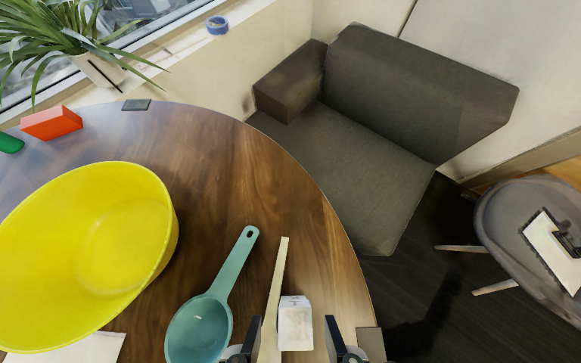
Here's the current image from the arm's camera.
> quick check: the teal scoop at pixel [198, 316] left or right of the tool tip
left
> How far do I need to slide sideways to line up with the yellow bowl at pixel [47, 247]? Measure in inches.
11in to the left
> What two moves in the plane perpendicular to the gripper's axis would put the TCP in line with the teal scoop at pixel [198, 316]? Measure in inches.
4in to the left; 1in down
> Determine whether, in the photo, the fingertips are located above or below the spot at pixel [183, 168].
below
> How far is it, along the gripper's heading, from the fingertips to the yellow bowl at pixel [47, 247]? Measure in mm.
50mm
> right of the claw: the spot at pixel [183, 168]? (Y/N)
N
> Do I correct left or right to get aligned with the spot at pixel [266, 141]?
left
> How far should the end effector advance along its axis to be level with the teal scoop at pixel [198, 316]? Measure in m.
0.06m
